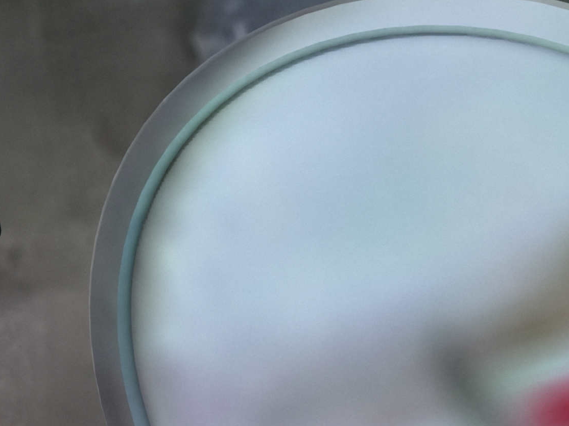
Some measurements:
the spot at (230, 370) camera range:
304 millimeters
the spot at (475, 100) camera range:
261 millimeters
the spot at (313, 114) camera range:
282 millimeters
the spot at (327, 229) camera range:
285 millimeters
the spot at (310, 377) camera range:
292 millimeters
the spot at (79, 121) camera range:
564 millimeters
